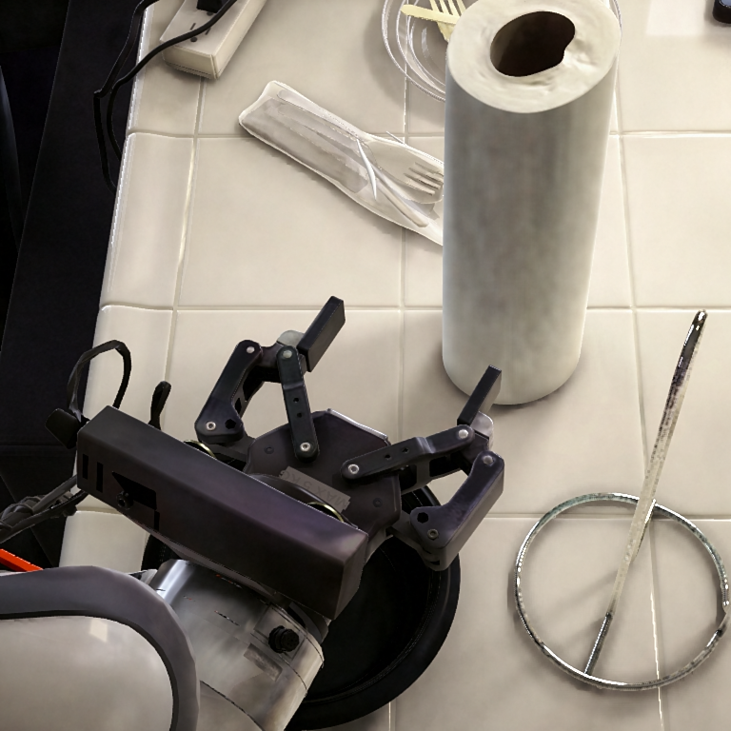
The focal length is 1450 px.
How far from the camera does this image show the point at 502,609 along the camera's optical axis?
859 mm

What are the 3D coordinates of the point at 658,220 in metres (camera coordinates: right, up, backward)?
(0.203, 0.101, -1.005)

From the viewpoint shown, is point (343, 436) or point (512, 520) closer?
point (343, 436)

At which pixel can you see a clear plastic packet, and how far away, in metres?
(403, 193), 1.011 metres

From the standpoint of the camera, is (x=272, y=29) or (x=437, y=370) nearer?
(x=437, y=370)

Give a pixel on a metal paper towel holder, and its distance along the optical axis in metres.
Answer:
(659,455), 0.679 metres

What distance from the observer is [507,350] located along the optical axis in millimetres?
875

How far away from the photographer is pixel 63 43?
1524mm

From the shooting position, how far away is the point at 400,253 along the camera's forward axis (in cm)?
100.1

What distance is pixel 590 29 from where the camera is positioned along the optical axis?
28.25 inches

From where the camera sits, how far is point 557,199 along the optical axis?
2.482 feet

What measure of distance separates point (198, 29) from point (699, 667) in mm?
582

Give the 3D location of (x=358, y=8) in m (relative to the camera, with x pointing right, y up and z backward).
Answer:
(-0.006, 0.278, -1.127)

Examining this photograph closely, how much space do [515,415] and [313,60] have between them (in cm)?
34.3

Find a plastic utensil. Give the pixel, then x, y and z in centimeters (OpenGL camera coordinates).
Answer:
[438, 15], at (5.5, 26.5, -109.6)

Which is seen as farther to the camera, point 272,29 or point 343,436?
point 272,29

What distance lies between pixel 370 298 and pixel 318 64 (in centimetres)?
22.0

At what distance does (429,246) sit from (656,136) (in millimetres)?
190

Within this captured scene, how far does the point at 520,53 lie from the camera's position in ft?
2.464

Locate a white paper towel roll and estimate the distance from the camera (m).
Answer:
[503, 165], 0.729 m

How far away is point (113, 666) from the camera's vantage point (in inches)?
19.52
